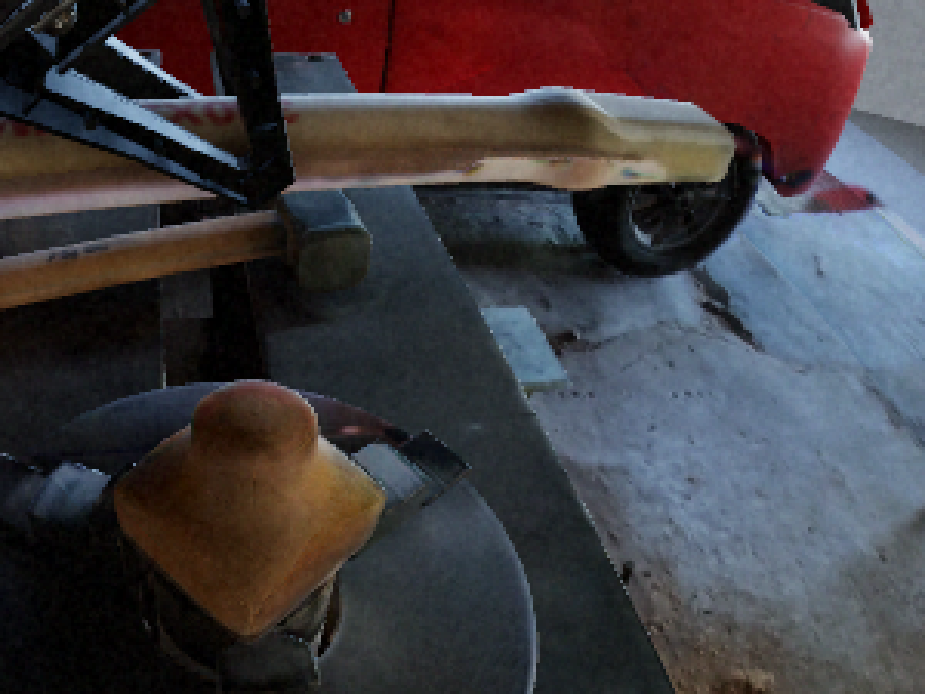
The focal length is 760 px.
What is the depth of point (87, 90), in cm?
14.1
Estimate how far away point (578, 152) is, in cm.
20.3
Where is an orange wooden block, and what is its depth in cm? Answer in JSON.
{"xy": [263, 553], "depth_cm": 16.2}
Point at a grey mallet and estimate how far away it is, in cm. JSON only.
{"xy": [316, 235], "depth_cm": 43.2}
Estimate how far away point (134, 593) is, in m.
0.203
